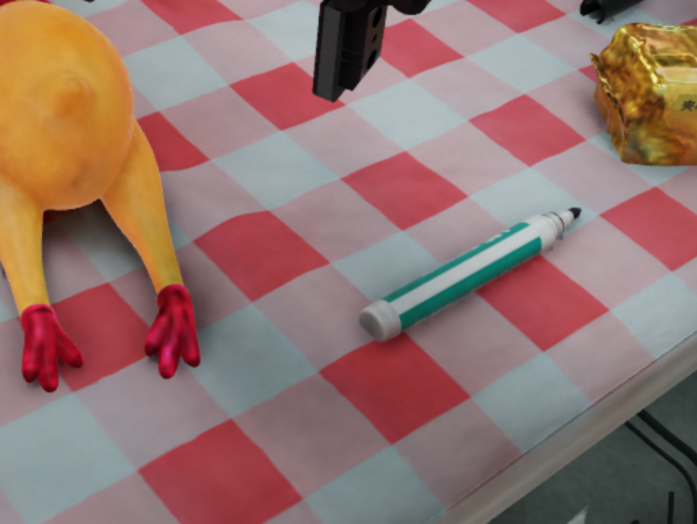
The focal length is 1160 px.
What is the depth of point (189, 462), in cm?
39.5
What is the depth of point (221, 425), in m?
0.41
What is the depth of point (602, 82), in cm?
54.9
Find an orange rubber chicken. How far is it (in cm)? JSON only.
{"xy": [41, 105], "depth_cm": 43.9}
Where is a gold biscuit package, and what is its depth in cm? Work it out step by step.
Position in the image: (667, 124)
Edges: (676, 26), (676, 165)
Size in the image = 165 − 26 = 139 px
Physical size ≈ 6.6 cm
Distance = focal length × physical size / size in the image = 1160 × 6.6 / 139 = 55.1 cm
